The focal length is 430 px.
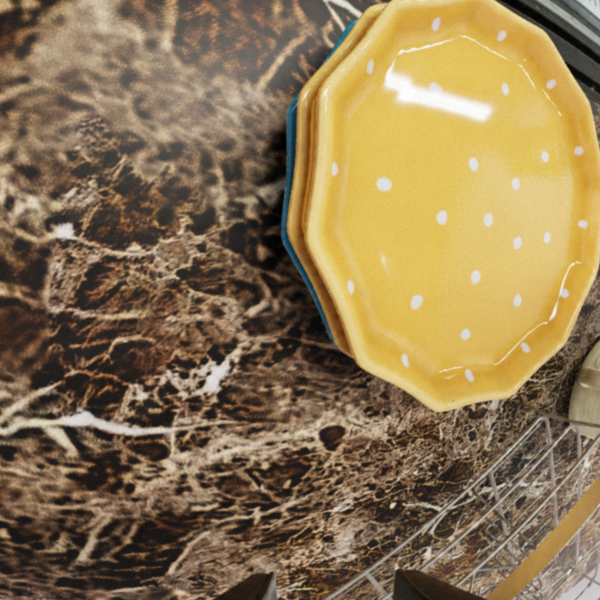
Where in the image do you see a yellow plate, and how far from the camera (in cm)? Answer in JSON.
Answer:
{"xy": [509, 163], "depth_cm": 18.7}

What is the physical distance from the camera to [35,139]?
0.471 ft

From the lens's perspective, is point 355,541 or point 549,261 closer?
point 549,261

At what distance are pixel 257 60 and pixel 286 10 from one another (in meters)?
0.032

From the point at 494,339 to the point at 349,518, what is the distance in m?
0.146

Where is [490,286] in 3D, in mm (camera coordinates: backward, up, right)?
(-197, 7, 94)

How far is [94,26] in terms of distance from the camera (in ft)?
0.463

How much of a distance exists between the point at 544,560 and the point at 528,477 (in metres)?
0.184

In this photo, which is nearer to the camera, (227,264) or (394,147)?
(394,147)

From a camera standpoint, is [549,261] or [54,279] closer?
[54,279]

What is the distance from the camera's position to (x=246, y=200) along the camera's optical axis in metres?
0.185

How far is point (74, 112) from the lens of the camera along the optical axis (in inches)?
5.82

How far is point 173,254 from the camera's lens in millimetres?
177

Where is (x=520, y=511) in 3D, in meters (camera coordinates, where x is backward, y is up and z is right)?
(-0.343, -0.208, 0.214)

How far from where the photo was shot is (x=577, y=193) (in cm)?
21.2

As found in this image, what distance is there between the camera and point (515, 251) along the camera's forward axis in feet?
0.656

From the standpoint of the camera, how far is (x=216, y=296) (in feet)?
0.619

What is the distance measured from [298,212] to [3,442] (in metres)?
0.172
